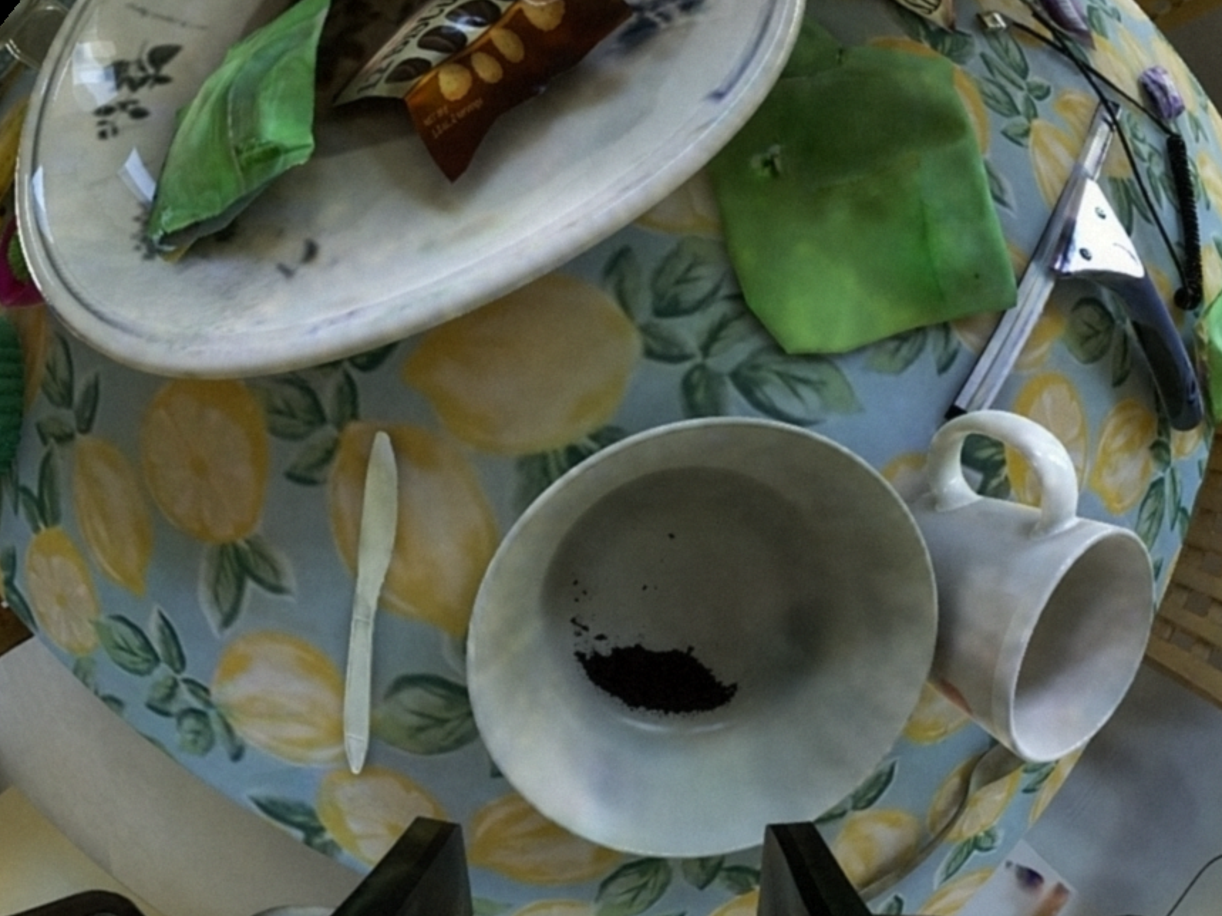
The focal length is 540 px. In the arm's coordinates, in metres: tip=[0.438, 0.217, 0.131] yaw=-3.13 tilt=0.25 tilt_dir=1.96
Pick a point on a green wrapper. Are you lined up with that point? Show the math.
Green wrapper: pixel (221, 171)
Going straight down, the gripper lands at: (588, 613)
Offset right in the image ≈ -0.138 m
Offset up in the image ≈ 0.172 m
Image right, in the arm's axes = (cos(yaw), sin(yaw)) = (cos(-3.13), sin(-3.13)) = (-1.000, -0.012)
Image up, in the arm's axes = (-sin(yaw), cos(yaw)) = (0.012, -1.000)
Move = offset right × image right + offset up × image up = -0.138 × (-1.000, -0.012) + 0.172 × (0.012, -1.000) = (0.140, -0.170) m
New position = tip + move = (0.438, 0.217) + (0.140, -0.170) = (0.578, 0.047) m
Distance to move = √(0.140² + (-0.170)²) = 0.220 m
Lined up (within 0.02 m)? 0.220 ≥ 0.02, so no
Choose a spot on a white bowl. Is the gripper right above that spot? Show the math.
White bowl: pixel (700, 507)
Going straight down, the gripper lands at: (588, 613)
Offset right in the image ≈ 0.042 m
Offset up in the image ≈ 0.041 m
Image right, in the arm's axes = (cos(yaw), sin(yaw)) = (cos(-3.13), sin(-3.13)) = (-1.000, -0.012)
Image up, in the arm's axes = (-sin(yaw), cos(yaw)) = (0.012, -1.000)
Move = offset right × image right + offset up × image up = 0.042 × (-1.000, -0.012) + 0.041 × (0.012, -1.000) = (-0.042, -0.042) m
New position = tip + move = (0.438, 0.217) + (-0.042, -0.042) = (0.396, 0.175) m
Distance to move = √((-0.042)² + (-0.042)²) = 0.059 m
Lined up (within 0.02 m)? 0.059 ≥ 0.02, so no
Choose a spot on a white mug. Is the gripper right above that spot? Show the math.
White mug: pixel (1057, 612)
Going straight down, the gripper lands at: (588, 613)
Offset right in the image ≈ 0.195 m
Offset up in the image ≈ -0.001 m
Image right, in the arm's axes = (cos(yaw), sin(yaw)) = (cos(-3.13), sin(-3.13)) = (-1.000, -0.012)
Image up, in the arm's axes = (-sin(yaw), cos(yaw)) = (0.012, -1.000)
Move = offset right × image right + offset up × image up = 0.195 × (-1.000, -0.012) + (-0.001) × (0.012, -1.000) = (-0.195, -0.001) m
New position = tip + move = (0.438, 0.217) + (-0.195, -0.001) = (0.243, 0.216) m
Distance to move = √((-0.195)² + (-0.001)²) = 0.195 m
Lined up (within 0.02 m)? 0.195 ≥ 0.02, so no
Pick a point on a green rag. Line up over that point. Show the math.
Green rag: pixel (862, 137)
Going straight down, the gripper lands at: (588, 613)
Offset right in the image ≈ 0.103 m
Offset up in the image ≈ 0.187 m
Image right, in the arm's axes = (cos(yaw), sin(yaw)) = (cos(-3.13), sin(-3.13)) = (-1.000, -0.012)
Image up, in the arm's axes = (-sin(yaw), cos(yaw)) = (0.012, -1.000)
Move = offset right × image right + offset up × image up = 0.103 × (-1.000, -0.012) + 0.187 × (0.012, -1.000) = (-0.101, -0.188) m
New position = tip + move = (0.438, 0.217) + (-0.101, -0.188) = (0.337, 0.029) m
Distance to move = √((-0.101)² + (-0.188)²) = 0.213 m
Already lined up (within 0.02 m)? 0.213 ≥ 0.02, so no
